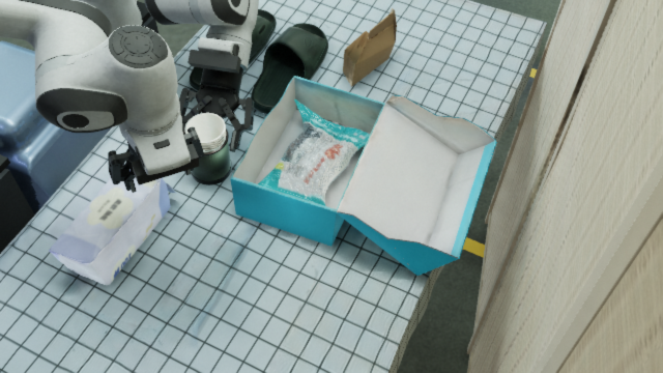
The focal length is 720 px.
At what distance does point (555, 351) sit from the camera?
787 mm

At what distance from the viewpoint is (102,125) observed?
3.054 feet

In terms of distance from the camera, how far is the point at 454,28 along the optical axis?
164.2cm

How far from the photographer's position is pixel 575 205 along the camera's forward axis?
90.0 cm

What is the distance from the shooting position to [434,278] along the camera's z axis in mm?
1326

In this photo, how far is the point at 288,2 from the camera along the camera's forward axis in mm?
1693

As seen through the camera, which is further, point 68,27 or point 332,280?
point 332,280

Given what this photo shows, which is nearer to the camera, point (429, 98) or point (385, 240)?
point (385, 240)

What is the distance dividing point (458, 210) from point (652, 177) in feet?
2.330

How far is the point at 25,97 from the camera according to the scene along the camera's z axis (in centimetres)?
146.2

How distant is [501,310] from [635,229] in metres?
0.908

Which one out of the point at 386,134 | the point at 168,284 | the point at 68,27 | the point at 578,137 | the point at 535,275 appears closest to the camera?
the point at 68,27

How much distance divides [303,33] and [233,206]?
444mm

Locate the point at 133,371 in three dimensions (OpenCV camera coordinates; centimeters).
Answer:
(-31.8, 29.6, 114.9)

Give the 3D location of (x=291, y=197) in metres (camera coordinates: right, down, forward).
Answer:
(-0.068, 0.019, 1.230)

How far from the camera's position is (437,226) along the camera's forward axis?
1.300 m

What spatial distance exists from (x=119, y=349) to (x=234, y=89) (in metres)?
0.511

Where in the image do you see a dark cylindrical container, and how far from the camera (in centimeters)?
(214, 170), 133.8 centimeters
